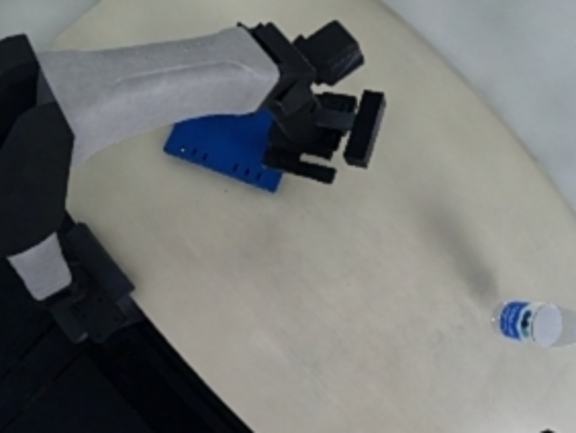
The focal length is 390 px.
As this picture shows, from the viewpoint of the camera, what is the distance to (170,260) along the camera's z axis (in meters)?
0.577

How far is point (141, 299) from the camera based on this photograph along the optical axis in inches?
22.27

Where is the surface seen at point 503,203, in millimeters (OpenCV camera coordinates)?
(382, -24, 614)

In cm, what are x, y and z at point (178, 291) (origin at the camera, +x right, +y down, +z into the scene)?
(-16.7, 11.5, 57.0)

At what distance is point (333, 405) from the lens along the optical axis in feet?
1.820

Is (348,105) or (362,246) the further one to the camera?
(362,246)

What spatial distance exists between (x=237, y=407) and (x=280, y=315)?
162 millimetres

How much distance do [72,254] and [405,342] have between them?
54.4 cm

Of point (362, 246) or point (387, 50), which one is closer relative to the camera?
point (362, 246)

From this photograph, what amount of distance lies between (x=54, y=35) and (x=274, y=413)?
811 millimetres

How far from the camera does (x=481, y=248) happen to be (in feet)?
1.971

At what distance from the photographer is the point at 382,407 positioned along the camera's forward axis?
55.7 cm

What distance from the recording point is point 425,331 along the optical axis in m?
0.577

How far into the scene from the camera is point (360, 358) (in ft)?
1.861

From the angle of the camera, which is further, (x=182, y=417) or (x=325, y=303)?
(x=182, y=417)

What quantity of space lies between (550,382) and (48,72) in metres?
0.844

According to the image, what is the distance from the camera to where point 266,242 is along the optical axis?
1.927 ft

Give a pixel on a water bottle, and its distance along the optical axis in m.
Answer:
(517, 321), 0.496 m
